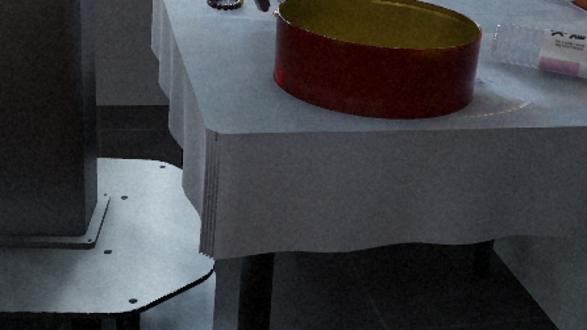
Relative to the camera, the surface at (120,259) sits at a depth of 1.36 m.
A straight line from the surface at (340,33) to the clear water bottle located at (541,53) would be 0.30 m long.
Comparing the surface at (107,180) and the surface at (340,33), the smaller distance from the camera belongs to the surface at (340,33).
